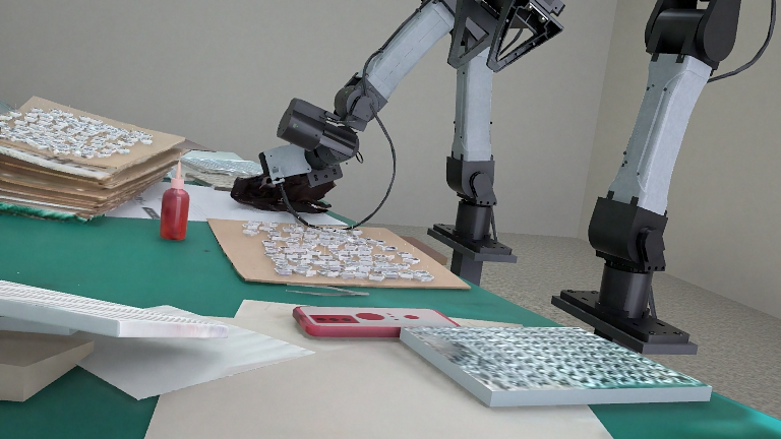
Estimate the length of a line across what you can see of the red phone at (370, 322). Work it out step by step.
Actual span ~ 16.7 cm
Edges: (297, 321), (457, 324)
Span in the image = sqrt((457 - 297)**2 + (324 - 321)**2) = 160 px
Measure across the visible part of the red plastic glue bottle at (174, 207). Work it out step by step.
Actual span ~ 7.4 cm
Edges: (172, 239), (176, 189)
Span in the image = sqrt((176 - 172)**2 + (239 - 189)**2) = 50 px
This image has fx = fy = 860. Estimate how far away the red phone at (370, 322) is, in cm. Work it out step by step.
Depth = focal length * actual span / span in the image = 860 * 16.7 / 160 = 89.8 cm
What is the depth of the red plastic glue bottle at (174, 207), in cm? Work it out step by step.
Depth = focal length * actual span / span in the image = 860 * 7.4 / 50 = 127.3 cm
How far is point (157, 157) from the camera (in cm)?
157.6
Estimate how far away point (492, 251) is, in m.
1.451
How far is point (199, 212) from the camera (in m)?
1.477
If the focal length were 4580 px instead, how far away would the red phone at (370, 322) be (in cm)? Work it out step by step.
Depth = focal length * actual span / span in the image = 4580 * 16.7 / 160 = 478.0 cm
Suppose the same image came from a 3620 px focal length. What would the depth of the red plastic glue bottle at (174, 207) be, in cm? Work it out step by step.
Depth = focal length * actual span / span in the image = 3620 * 7.4 / 50 = 535.8 cm
